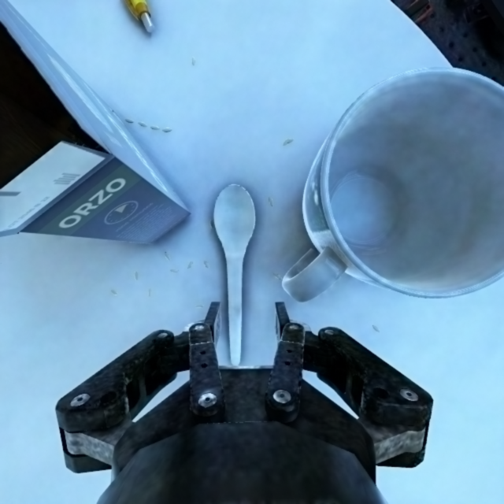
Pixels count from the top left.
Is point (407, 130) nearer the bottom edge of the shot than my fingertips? No.
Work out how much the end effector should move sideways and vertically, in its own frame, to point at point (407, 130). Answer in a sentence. To line the gripper up with point (407, 130) in its own frame, it should move 11.4 centimeters right and 13.4 centimeters up.
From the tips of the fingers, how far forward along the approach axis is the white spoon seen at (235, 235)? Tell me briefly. About 3.7 centimeters along the axis.
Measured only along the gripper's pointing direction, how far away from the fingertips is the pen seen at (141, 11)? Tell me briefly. 6.1 centimeters more.
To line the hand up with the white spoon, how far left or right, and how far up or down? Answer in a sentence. Move the gripper 1.1 centimeters left and 5.6 centimeters up.
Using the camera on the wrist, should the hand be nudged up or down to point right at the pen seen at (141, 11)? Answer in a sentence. Shift up, then it points at the pen seen at (141, 11).
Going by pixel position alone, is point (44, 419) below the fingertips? Yes.
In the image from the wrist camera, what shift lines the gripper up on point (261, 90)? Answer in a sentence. It needs 1.0 centimeters right and 17.7 centimeters up.
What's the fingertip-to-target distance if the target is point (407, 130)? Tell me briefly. 17.7 centimeters in a straight line.
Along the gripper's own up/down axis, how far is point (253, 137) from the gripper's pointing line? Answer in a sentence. Point (253, 137) is 13.8 centimeters up.
